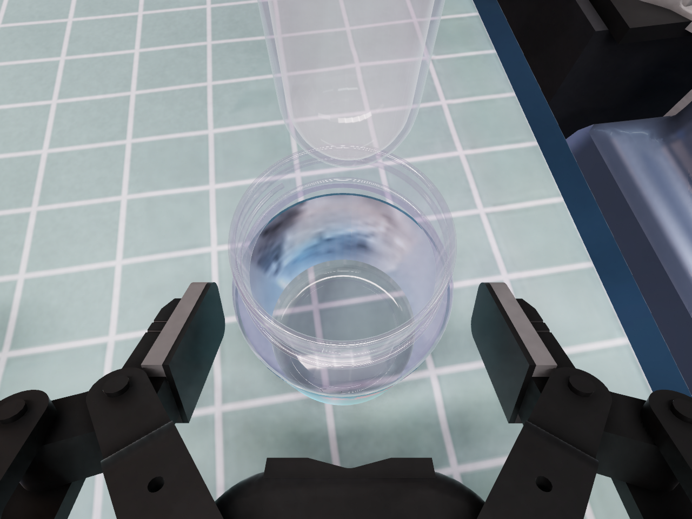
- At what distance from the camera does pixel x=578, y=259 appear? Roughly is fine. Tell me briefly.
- That's 19 centimeters.
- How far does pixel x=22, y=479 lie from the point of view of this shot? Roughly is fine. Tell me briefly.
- It's about 8 centimeters away.
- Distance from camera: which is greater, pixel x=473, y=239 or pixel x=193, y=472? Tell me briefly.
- Farther: pixel x=473, y=239
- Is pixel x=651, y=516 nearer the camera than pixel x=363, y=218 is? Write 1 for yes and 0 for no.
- 1
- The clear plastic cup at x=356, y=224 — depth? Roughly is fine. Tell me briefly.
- Roughly 15 centimeters from the viewpoint.
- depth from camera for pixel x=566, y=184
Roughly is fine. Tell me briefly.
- Around 22 centimeters.
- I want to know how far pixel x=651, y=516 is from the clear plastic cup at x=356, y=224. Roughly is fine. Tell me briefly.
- Approximately 11 centimeters.
